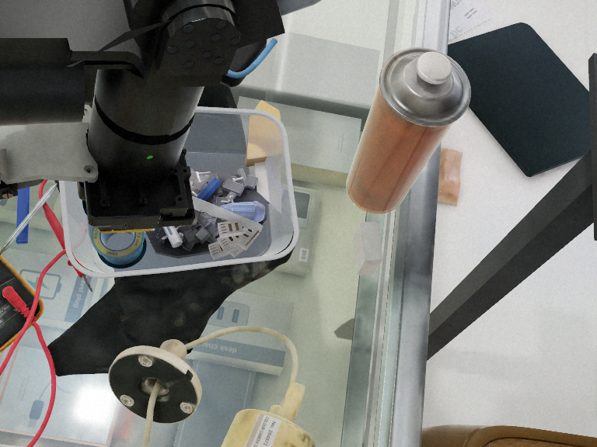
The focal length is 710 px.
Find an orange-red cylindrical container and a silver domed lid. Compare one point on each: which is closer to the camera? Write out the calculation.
Orange-red cylindrical container: at (383, 177), depth ~ 56.6 cm
Silver domed lid: at (438, 83), depth ~ 47.7 cm
Compare the depths: 47.7 < 56.6
Closer to the camera: silver domed lid
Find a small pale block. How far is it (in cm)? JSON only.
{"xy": [364, 240], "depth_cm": 58.2}
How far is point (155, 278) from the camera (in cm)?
57.7
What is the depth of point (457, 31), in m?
1.786
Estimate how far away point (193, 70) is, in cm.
31.2
